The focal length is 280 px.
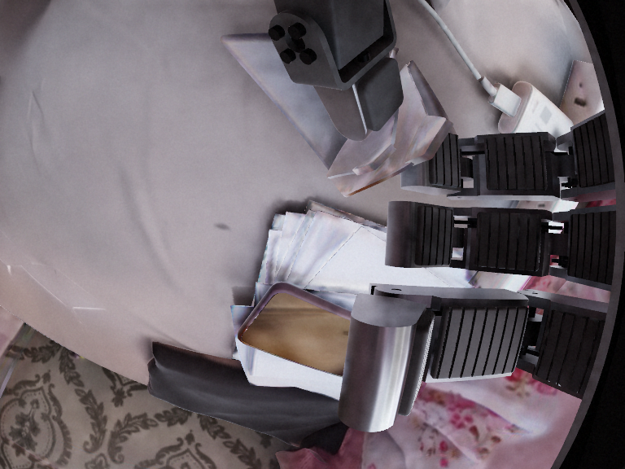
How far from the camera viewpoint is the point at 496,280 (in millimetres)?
205

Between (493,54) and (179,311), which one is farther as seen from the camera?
(179,311)

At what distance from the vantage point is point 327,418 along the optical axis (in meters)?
0.391

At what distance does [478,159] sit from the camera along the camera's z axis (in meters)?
0.095

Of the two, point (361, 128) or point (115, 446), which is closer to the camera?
point (361, 128)

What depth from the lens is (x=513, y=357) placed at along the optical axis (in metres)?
0.061

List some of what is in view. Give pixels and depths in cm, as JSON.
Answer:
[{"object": "phone", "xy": [285, 330], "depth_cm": 20.7}, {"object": "black cushion", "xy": [297, 415], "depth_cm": 36.7}]

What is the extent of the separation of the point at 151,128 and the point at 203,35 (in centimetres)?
6.8

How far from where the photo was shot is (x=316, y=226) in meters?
0.179

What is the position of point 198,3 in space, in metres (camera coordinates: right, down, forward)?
(-0.064, -0.130, 0.110)

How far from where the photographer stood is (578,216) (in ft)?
0.200

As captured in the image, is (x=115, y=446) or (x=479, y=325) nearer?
(x=479, y=325)

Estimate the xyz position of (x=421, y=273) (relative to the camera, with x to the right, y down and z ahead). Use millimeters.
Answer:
(84, 30, 202)

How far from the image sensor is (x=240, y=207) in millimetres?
187

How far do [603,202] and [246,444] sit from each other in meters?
0.760

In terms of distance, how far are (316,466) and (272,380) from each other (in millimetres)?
265

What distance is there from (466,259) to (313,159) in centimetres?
10.9

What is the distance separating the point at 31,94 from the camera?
119mm
